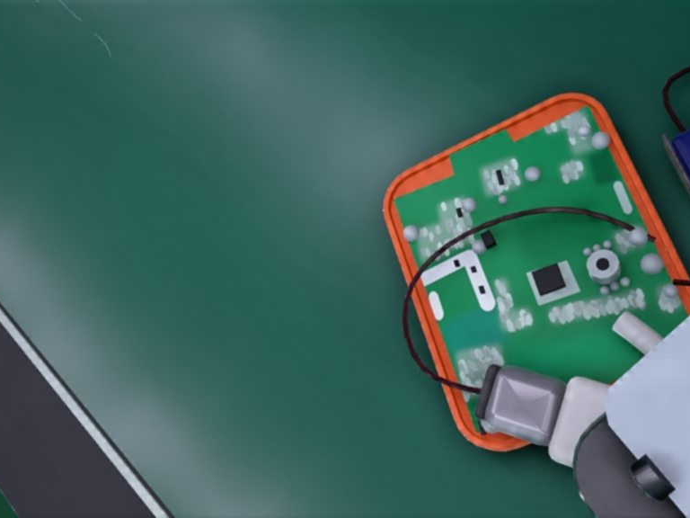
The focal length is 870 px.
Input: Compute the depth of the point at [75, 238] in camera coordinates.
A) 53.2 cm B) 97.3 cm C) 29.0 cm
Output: C
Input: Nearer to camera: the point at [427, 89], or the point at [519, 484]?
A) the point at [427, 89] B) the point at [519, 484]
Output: B
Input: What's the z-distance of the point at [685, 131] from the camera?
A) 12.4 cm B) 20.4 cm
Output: B
